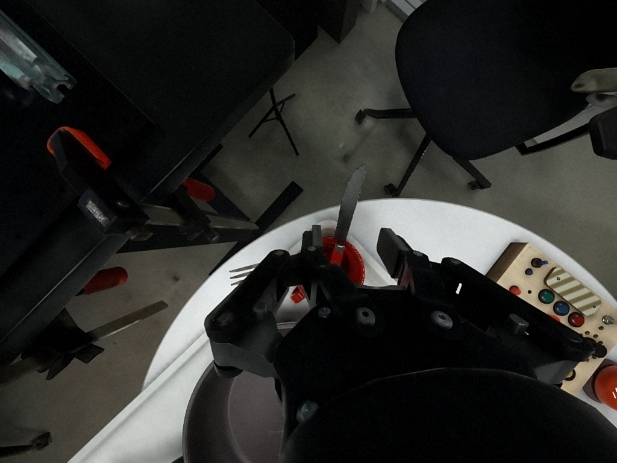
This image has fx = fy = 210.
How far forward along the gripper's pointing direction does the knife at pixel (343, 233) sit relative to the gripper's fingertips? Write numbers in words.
eight centimetres
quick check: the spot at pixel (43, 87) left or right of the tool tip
left
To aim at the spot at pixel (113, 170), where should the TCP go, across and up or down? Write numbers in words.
left: twenty centimetres and up: five centimetres
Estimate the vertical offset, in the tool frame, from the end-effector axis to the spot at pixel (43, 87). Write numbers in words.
up: eleven centimetres
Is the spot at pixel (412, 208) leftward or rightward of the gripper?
right
